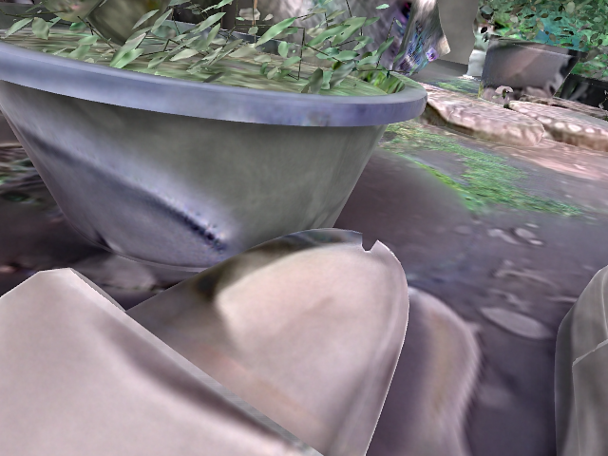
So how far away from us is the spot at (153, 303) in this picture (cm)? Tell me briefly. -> Estimated at 14.2 cm.
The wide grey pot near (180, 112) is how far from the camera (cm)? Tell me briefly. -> Around 13.7 cm.
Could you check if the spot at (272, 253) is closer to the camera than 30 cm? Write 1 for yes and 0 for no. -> 1
